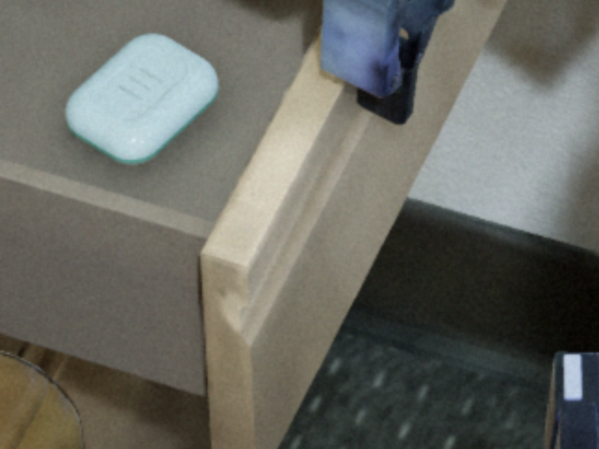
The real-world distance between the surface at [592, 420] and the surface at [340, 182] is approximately 1ft.
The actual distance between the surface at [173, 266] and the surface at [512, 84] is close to 2ft.
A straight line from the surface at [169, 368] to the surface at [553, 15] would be 2ft long.
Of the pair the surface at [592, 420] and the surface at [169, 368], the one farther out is the surface at [169, 368].
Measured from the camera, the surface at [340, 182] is 6ft away.
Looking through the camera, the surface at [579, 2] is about 8ft away.
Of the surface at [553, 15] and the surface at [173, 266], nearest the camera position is the surface at [173, 266].
